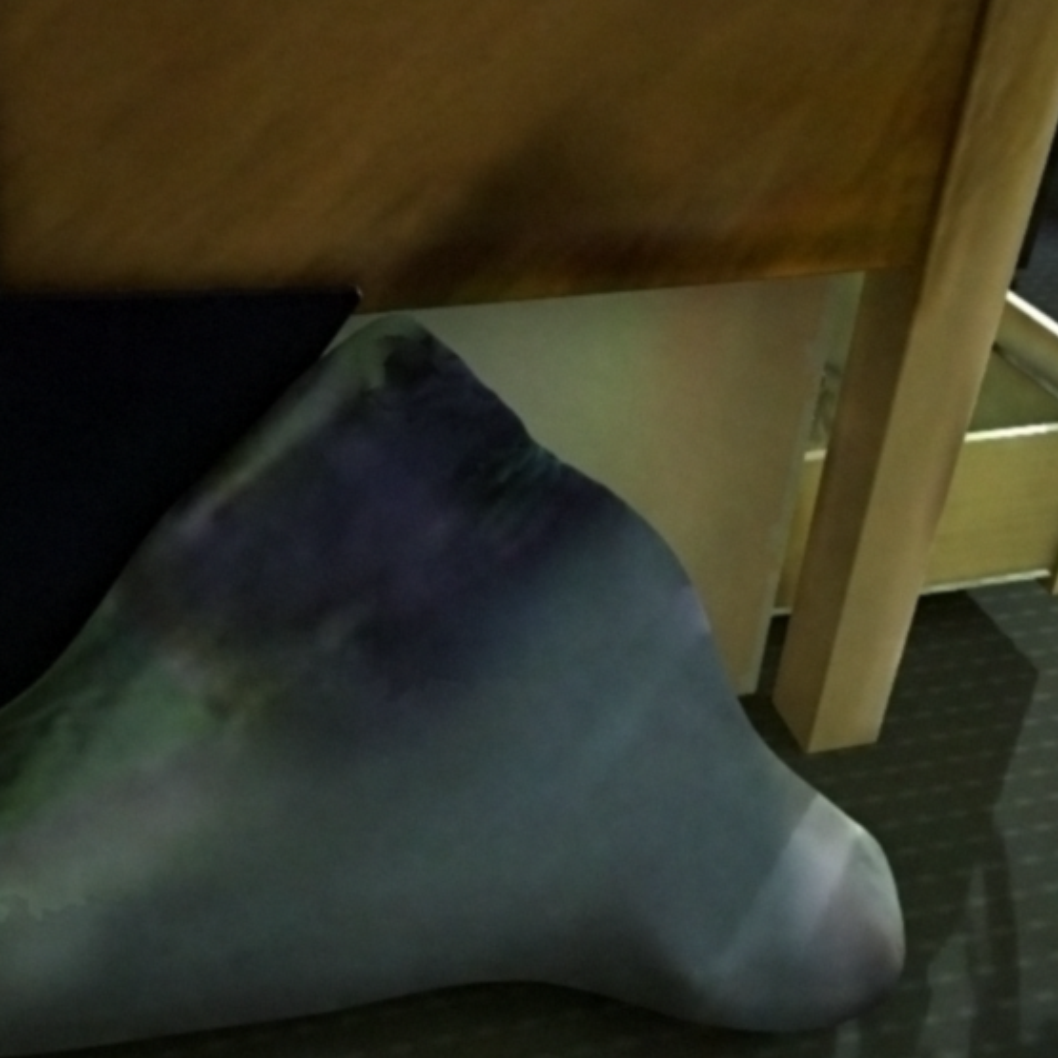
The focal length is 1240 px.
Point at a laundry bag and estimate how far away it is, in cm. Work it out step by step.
Position in the image: (511, 643)
Endpoints: (359, 329), (383, 998)
Size in the image = √((383 − 359)² + (998 − 329)²) = 669 px
Physical size ≈ 36.4 cm
Depth = focal length × physical size / size in the image = 1240 × 36.4 / 669 = 67.5 cm
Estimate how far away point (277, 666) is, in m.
0.689
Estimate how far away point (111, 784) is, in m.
0.654
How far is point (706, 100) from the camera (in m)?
0.647
